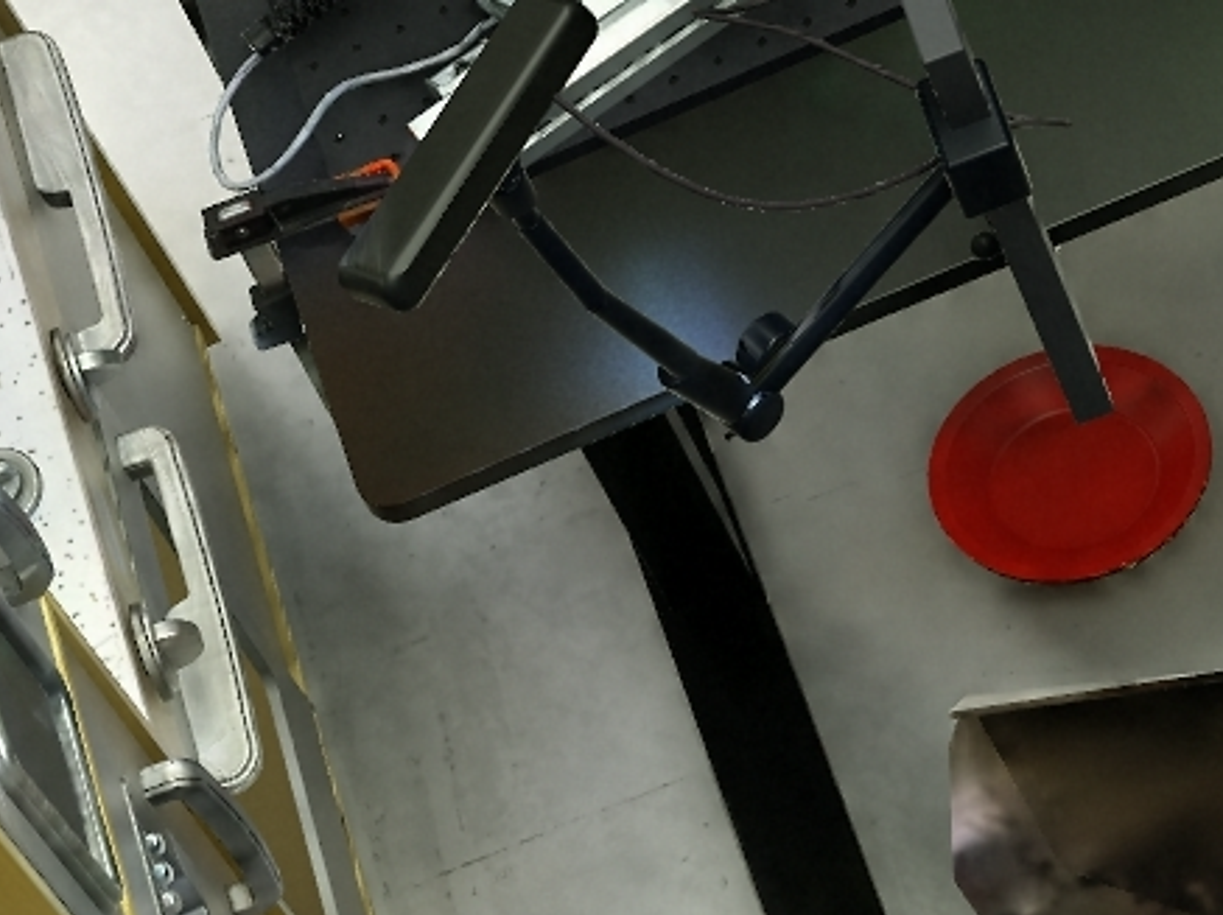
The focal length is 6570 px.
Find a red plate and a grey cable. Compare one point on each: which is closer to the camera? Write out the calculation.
Red plate: at (1000, 479), depth ≈ 407.4 cm
Grey cable: at (239, 186), depth ≈ 345.6 cm
Compare the depths: 345.6 < 407.4
Closer: grey cable
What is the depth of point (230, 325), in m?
4.329
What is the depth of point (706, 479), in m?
4.032
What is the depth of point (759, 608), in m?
4.071
